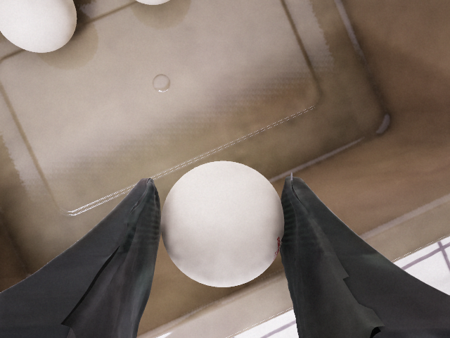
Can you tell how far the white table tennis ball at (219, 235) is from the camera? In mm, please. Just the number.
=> 100
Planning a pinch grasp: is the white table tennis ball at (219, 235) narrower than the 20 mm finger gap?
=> No.
